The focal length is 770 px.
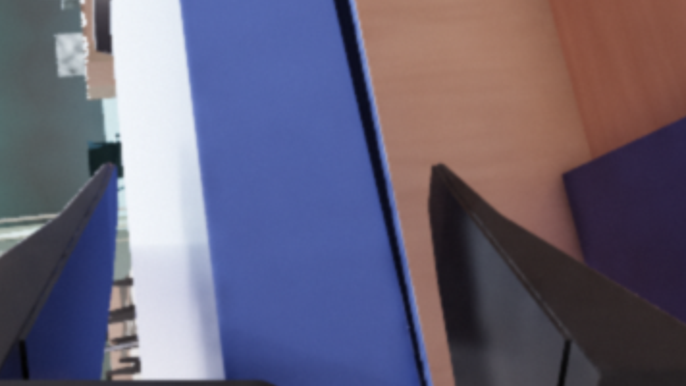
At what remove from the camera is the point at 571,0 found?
771mm

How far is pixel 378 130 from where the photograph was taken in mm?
156

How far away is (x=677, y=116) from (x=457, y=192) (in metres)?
0.555

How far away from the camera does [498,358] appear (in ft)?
0.490

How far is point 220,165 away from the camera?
14.5 cm

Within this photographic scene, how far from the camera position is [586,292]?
13.5 cm

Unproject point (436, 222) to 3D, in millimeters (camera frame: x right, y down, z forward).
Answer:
(21, 6, 182)

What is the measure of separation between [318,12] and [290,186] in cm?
3.8

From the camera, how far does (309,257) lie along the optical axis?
146 millimetres

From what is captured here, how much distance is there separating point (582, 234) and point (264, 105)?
0.635 meters

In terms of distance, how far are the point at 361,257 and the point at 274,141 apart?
2.7 centimetres

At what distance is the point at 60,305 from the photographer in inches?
5.13

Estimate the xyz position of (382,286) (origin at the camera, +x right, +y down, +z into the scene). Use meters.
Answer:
(0.007, 0.017, 0.149)

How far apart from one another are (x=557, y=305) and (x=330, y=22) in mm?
70

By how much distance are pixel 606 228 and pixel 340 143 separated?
600mm

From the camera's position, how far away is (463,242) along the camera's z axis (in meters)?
0.164

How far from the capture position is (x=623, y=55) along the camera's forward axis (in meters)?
0.714

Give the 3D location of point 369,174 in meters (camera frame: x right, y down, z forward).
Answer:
(0.005, -0.004, 0.154)
